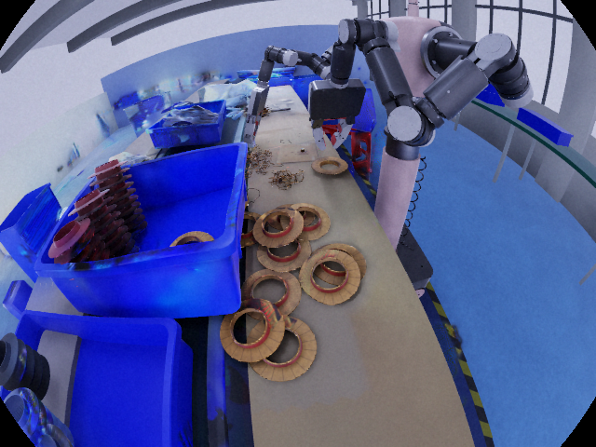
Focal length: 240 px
how far is it the surface at [409, 330] to the blue crate at [173, 133]
around 134.5 centimeters
whether the surface at [136, 304] is farther from the viewer than the blue crate at [173, 133]
no
How far off is the ribbed brown ring at [341, 163] from the surface at [136, 304]?
around 77.5 centimeters
What's the length of the vector from the surface at [507, 265] to the surface at [249, 360]?
around 194.1 centimeters
What's the depth of the ribbed brown ring at [341, 163] in this frame?
around 84.8 centimeters
Measure how far the surface at [267, 368] and the surface at [479, 386] are from each other.
around 126.0 centimeters
So how far away from us is the surface at [249, 360] in this picture?
around 36.8 centimeters
